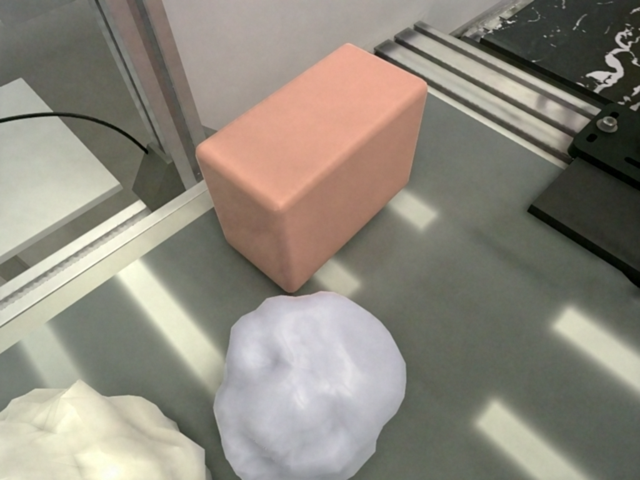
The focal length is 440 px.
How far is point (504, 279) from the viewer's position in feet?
0.95

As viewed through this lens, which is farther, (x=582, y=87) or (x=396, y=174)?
(x=582, y=87)

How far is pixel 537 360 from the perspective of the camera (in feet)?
0.85

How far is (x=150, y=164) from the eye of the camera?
0.33 meters

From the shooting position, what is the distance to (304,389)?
0.18 metres

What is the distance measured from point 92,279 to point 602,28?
0.52m

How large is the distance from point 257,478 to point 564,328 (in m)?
0.20

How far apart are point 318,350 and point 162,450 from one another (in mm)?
71

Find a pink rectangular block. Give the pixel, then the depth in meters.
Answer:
(360, 158), 0.243 meters

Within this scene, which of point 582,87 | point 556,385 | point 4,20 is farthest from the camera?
point 4,20

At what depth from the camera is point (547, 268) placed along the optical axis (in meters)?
0.29

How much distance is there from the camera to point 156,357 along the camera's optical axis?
0.872ft

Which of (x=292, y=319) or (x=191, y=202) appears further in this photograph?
(x=191, y=202)

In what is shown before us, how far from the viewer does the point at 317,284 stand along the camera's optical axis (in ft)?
0.95

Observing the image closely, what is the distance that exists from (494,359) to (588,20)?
0.39m

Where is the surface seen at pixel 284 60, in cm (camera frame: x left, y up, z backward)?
(3.0, 14.9, -36.5)

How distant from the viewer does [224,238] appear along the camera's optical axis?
1.026 feet

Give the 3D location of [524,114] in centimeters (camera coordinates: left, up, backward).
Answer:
(-17.7, 10.9, -38.1)
